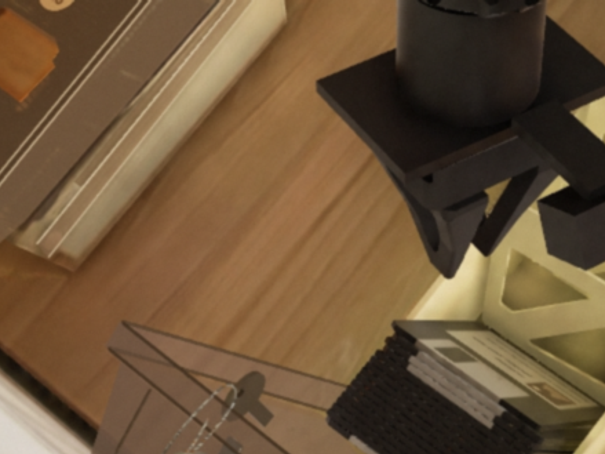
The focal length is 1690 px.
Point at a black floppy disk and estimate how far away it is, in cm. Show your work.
Location: (476, 358)
Edges: (425, 320), (581, 426)
Size in pixels = sqrt((581 - 425)**2 + (426 - 320)**2) = 189 px
True size ~ 9.4 cm
Depth = focal length * true size / size in pixels = 1690 * 9.4 / 189 = 84.1 cm
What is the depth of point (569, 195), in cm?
61.6
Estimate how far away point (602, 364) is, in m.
0.860
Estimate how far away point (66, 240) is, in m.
0.964
